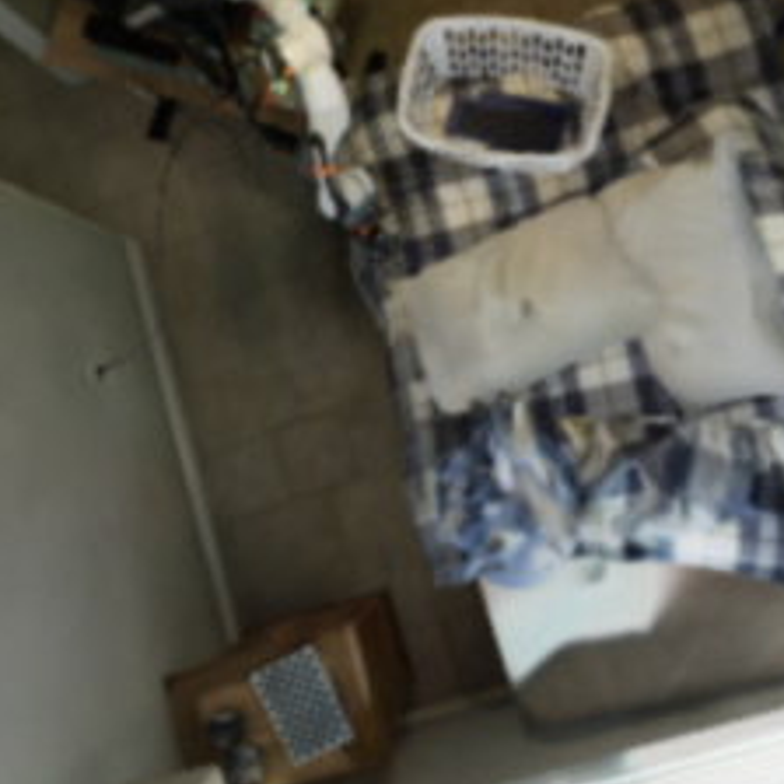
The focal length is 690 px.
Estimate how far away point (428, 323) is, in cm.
213.3
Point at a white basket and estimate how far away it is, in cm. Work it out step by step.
Pixel: (519, 26)
Opposite edges: (403, 76), (608, 110)
Size in pixels = sqrt((608 - 403)^2 + (110 - 76)^2) = 208 px
Real size ≈ 60.8 cm
Depth = focal length * real size / size in pixels = 690 * 60.8 / 208 = 201.7 cm
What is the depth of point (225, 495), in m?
2.923
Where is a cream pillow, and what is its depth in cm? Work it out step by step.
Pixel: (523, 323)
Opposite edges: (420, 350), (629, 257)
Size in pixels = sqrt((629 - 420)^2 + (350 - 257)^2) = 229 px
Real size ≈ 67.4 cm
Depth = focal length * real size / size in pixels = 690 * 67.4 / 229 = 203.1 cm
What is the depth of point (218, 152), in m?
3.110
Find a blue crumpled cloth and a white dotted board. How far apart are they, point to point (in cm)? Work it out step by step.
Blue crumpled cloth: at (526, 509), depth ≈ 204.1 cm
White dotted board: at (288, 691), depth ≈ 212.9 cm
Gap in the image plane ≈ 92.5 cm
Depth gap = 212.9 - 204.1 = 8.8 cm
Total distance = sqrt(gap in the image plane^2 + depth gap^2) = sqrt(92.5^2 + 8.8^2) = 92.9 cm
